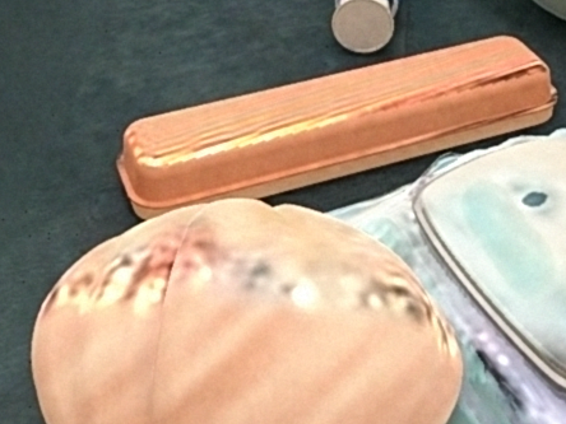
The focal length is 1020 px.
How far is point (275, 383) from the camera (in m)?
0.255
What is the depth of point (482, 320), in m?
0.305
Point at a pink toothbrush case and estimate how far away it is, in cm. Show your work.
Location: (426, 101)
Opposite edges: (119, 173), (546, 66)
Size in pixels = √((546 - 119)² + (173 - 66)²) = 440 px
True size ≈ 19.6 cm
Distance from the camera = focal length · true size / size in pixels = 1020 · 19.6 / 440 = 45.4 cm
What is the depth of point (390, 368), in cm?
26.2
